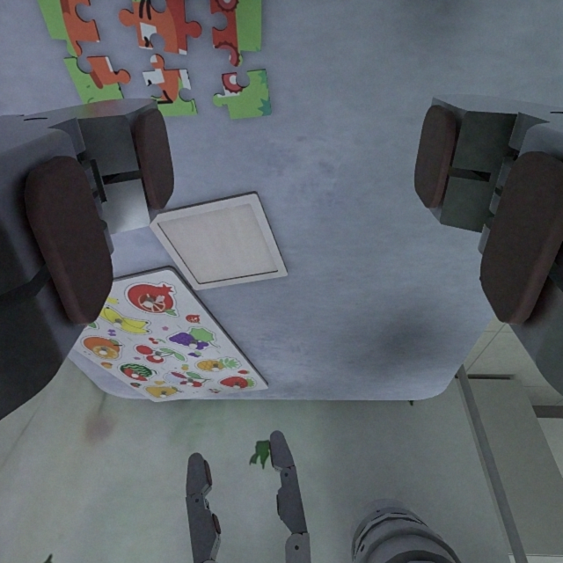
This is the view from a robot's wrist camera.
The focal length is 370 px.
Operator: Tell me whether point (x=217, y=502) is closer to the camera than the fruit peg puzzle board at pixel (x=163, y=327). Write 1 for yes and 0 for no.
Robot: 0
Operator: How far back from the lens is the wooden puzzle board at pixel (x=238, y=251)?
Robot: 361 mm
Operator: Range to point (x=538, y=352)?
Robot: 61 mm
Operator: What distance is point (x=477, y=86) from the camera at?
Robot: 242 mm
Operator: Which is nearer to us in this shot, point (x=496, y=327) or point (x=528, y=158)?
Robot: Point (x=528, y=158)
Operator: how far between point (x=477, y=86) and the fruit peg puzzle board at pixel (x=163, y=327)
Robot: 402 mm
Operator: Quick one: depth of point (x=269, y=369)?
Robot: 556 mm
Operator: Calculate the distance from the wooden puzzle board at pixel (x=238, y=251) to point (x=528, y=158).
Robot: 309 mm
